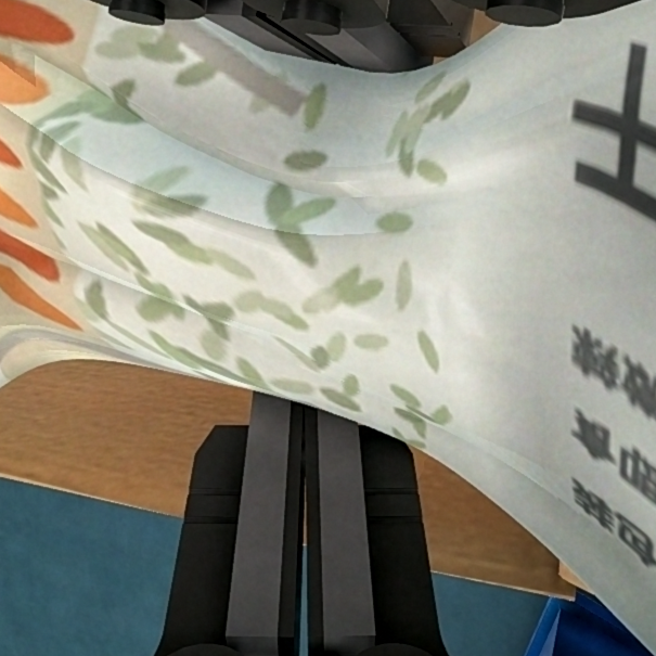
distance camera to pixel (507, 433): 0.076 m.
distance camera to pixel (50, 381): 0.301 m.
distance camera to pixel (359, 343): 0.077 m.
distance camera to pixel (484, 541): 0.196 m.
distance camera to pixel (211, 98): 0.085 m.
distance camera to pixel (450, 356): 0.075 m.
